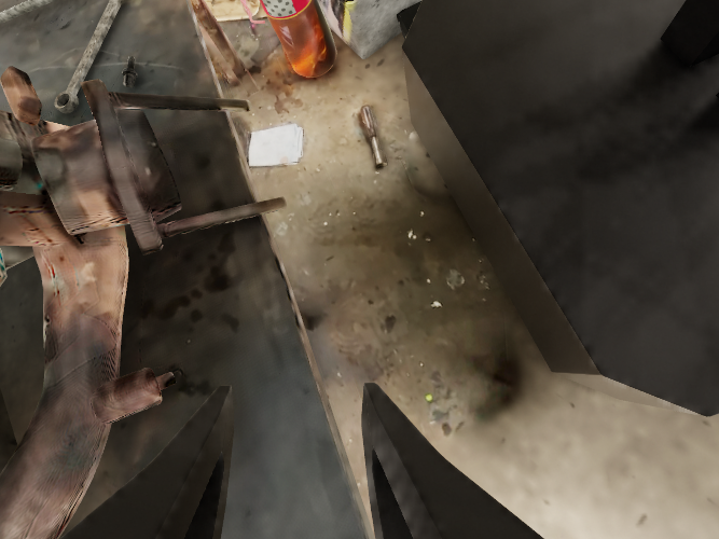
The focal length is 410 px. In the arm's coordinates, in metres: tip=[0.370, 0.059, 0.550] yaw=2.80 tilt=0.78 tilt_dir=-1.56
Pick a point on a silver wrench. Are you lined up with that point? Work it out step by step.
Silver wrench: pixel (77, 79)
Where the gripper would land if lowered straight down: (419, 371)
Gap right in the picture ≈ -0.240 m
Gap up in the picture ≈ 0.245 m
Picture right, in the arm's axes = (cos(yaw), sin(yaw)) = (cos(2.80), sin(2.80)) = (-0.942, 0.335)
Picture up, in the arm's axes = (-sin(yaw), cos(yaw)) = (-0.335, -0.942)
Move = gap right × picture right + gap up × picture up = -0.240 × (-0.942, 0.335) + 0.245 × (-0.335, -0.942) = (0.144, -0.311) m
New position = tip + move = (0.370, 0.059) + (0.144, -0.311) = (0.514, -0.252) m
Distance to move = √(0.144² + (-0.311)²) = 0.343 m
Lined up (within 0.02 m)? 0.343 ≥ 0.02, so no
